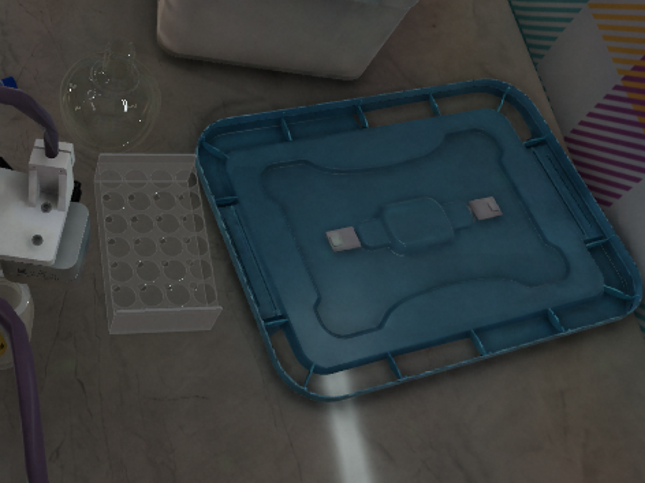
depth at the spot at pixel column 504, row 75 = 0.878 m
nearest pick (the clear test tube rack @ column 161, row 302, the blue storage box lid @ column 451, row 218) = the clear test tube rack
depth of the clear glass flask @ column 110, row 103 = 0.642 m
